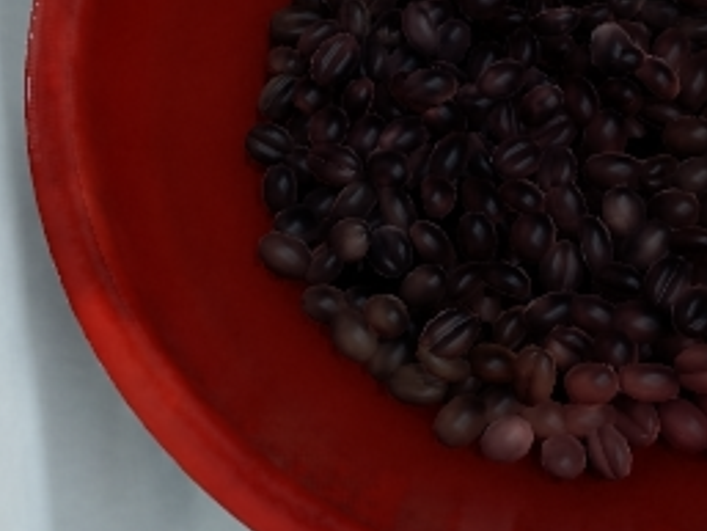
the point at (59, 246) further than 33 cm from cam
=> no
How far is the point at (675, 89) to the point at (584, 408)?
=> 5.3 cm
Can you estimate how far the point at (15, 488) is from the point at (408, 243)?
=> 7.2 cm
